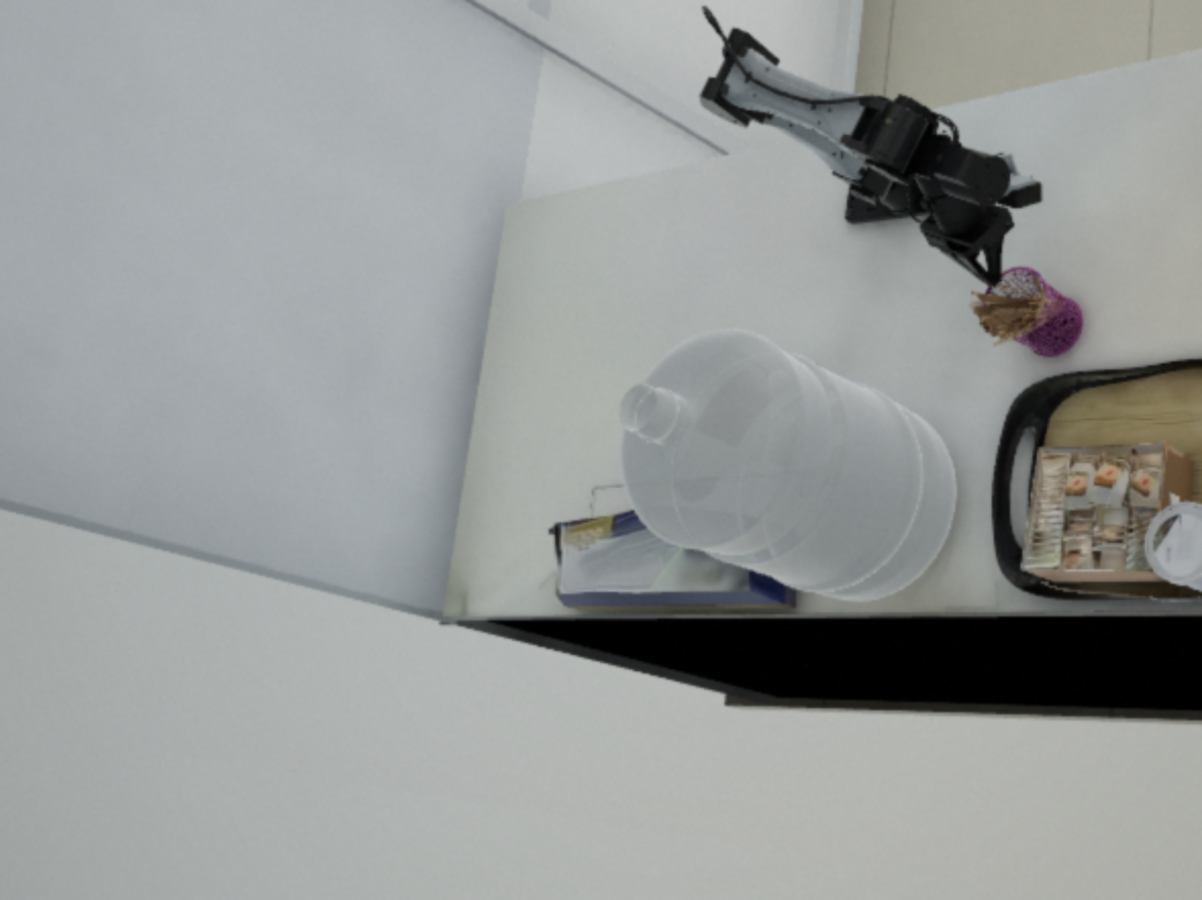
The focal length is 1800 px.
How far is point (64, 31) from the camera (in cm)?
243.6
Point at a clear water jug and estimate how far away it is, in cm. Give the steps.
Location: (878, 476)
Edge pixels: (739, 565), (830, 369)
Size in the image = √((830 - 739)² + (565 - 369)²) = 216 px
Real size ≈ 25.5 cm
Depth = focal length × real size / size in the image = 1800 × 25.5 / 216 = 212.5 cm
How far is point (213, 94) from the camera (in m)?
2.610
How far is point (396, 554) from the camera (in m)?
2.799
